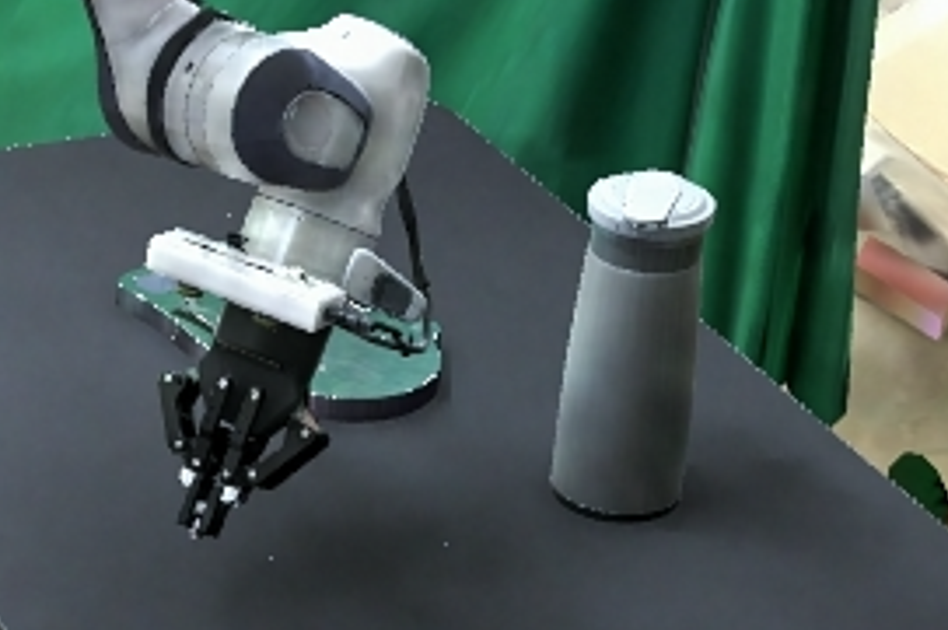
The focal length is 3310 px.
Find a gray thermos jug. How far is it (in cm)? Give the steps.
Position in the image: (620, 302)
Endpoints: (567, 366), (695, 382)
Apparent span = sqrt((695 - 567)**2 + (382 - 366)**2) = 129 px
Actual span ~ 9.0 cm
Depth = focal length * actual span / apparent span = 3310 * 9.0 / 129 = 230.9 cm
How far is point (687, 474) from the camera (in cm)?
243.4
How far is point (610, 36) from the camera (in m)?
2.96
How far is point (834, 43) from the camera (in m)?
2.85
